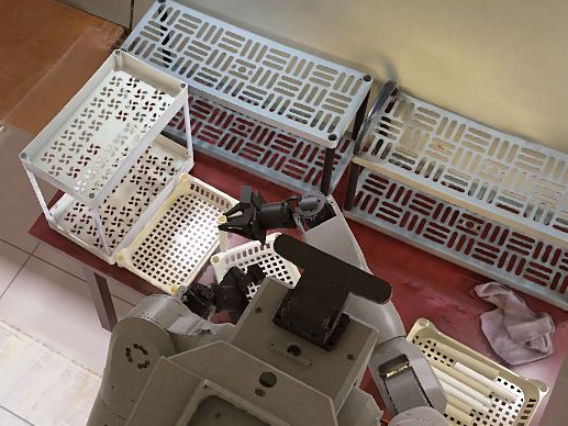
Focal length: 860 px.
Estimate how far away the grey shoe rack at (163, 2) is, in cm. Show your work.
Actual span ≈ 32.4 cm
Edge pixels: (214, 157), (260, 35)
Span in the image = sqrt((260 - 214)^2 + (157 - 35)^2) = 130 px
Depth = focal length * actual span / span in the image = 860 * 32.4 / 130 = 214.3 cm
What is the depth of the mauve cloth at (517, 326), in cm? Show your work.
Actual span ≈ 17.8 cm
Edge pixels: (508, 288), (527, 363)
Span in the image = sqrt((527 - 508)^2 + (363 - 288)^2) = 77 px
Depth = focal length * actual span / span in the image = 860 * 17.8 / 77 = 198.8 cm
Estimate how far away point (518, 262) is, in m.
1.981
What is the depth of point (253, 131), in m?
2.214
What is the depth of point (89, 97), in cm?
202.2
